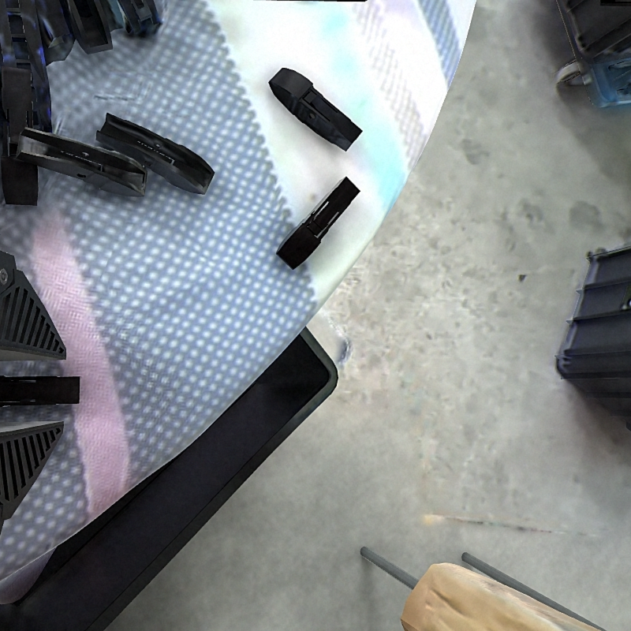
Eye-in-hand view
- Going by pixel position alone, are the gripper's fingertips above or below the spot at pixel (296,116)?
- Below.
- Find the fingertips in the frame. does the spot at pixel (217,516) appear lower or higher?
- Lower.
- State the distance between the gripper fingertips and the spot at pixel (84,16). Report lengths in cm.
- 17.1 cm.
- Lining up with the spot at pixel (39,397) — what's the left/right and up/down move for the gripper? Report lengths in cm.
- Right: 0.2 cm / down: 0.3 cm.
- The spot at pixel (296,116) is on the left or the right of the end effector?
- Right.
